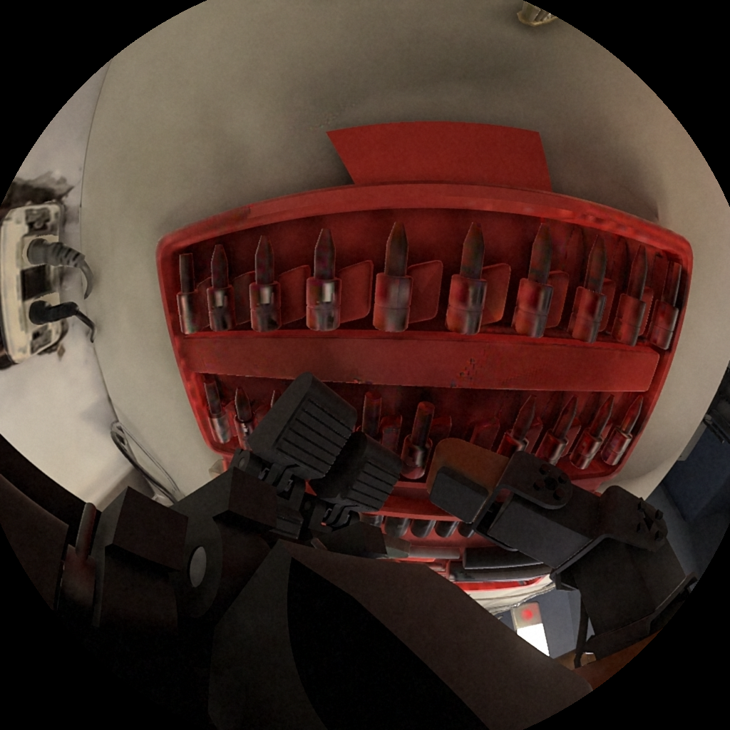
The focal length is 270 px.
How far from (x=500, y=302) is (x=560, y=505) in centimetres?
7.1

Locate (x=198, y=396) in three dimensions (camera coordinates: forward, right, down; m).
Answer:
(0.130, -0.091, 0.017)

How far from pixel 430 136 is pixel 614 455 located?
157 mm

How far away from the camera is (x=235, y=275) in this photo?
0.344 ft

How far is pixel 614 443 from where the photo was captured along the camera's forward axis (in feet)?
0.30

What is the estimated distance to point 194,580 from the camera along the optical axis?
0.049 ft

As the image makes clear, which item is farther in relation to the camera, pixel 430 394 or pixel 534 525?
pixel 430 394

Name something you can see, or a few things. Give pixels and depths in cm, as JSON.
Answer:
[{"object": "bit socket", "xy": [530, 309], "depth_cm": 7.5}]

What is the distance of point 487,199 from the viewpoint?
0.07 m

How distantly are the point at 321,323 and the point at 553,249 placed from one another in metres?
0.09

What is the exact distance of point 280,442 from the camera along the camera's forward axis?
0.07 m

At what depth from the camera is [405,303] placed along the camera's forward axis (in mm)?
85

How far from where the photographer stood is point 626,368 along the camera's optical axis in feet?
0.25

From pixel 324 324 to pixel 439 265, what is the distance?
4.3 centimetres

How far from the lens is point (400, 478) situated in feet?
0.39

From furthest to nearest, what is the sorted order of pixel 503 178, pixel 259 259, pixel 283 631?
pixel 259 259, pixel 503 178, pixel 283 631

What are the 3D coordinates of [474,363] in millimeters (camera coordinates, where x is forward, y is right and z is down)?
(93, 39, -1)
